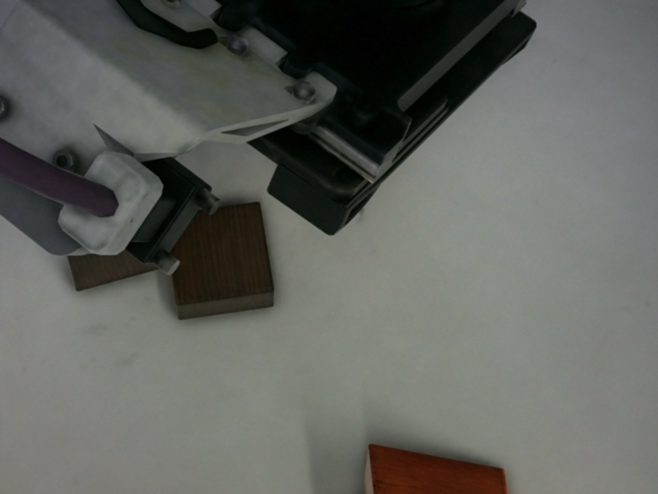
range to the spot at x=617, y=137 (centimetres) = 56.0
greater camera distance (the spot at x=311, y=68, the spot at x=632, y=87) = spot at x=632, y=87
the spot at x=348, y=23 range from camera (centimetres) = 41.8
